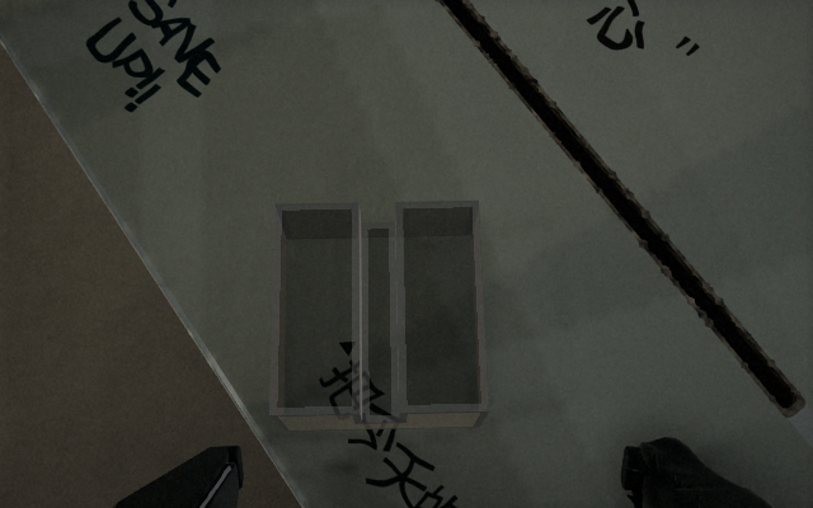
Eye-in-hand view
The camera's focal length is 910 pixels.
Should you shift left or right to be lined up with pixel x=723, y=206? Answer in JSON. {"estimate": "right"}
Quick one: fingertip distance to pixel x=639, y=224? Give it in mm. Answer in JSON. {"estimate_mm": 177}
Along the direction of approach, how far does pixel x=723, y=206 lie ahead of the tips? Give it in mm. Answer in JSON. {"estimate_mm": 41}
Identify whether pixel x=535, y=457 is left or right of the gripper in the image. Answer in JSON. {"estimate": "right"}
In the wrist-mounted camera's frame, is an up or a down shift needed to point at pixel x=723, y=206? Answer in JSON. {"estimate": "up"}
